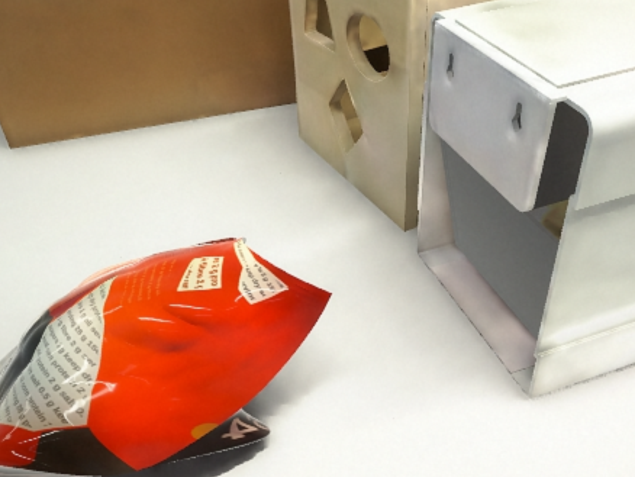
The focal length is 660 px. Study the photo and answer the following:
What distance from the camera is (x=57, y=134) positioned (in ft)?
1.687

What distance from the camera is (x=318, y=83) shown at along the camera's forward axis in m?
0.439

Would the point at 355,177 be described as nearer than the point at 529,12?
No

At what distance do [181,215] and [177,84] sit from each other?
0.448 ft

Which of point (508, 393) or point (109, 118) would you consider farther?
point (109, 118)

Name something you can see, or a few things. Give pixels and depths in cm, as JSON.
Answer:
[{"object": "snack bag", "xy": [132, 354], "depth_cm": 23.6}, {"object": "container", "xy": [590, 128], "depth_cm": 21.5}]

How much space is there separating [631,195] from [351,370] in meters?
0.144

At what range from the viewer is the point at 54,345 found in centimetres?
23.9

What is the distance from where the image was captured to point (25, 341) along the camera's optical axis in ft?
0.848

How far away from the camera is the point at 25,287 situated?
1.238 feet

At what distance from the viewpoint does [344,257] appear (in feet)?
1.255

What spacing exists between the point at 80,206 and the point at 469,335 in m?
0.270

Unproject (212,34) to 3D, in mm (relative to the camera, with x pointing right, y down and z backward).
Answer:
(-78, -152, -497)

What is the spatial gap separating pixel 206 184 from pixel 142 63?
0.383 ft

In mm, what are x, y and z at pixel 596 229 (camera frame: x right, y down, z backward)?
(102, -3, -245)

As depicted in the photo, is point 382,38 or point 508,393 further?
point 382,38

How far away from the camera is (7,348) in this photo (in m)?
0.338

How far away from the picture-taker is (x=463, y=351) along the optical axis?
319 mm
